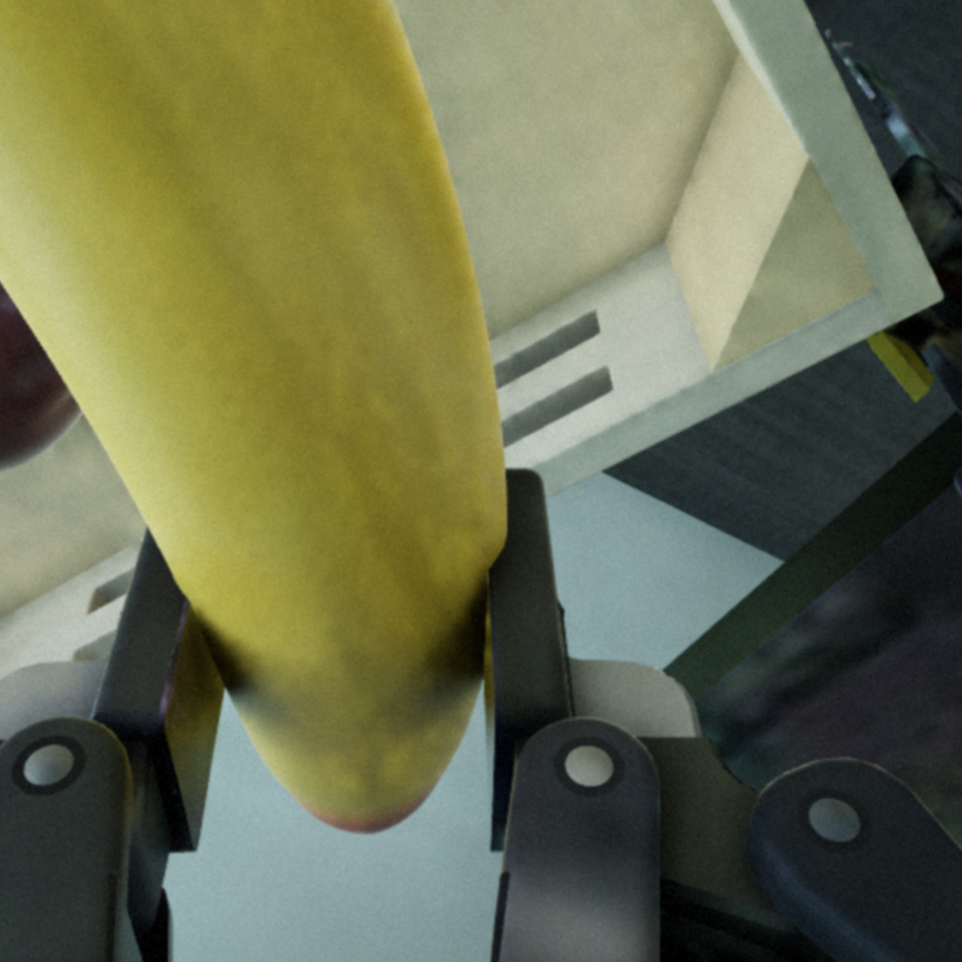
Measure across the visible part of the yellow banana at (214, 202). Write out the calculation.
Actual span ≈ 3.5 cm
Edges: (31, 327), (416, 66)
Span in pixels = √((416 - 31)² + (327 - 66)²) = 465 px
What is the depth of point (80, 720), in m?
0.097
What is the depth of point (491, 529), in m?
0.113
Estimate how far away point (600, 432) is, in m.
0.210
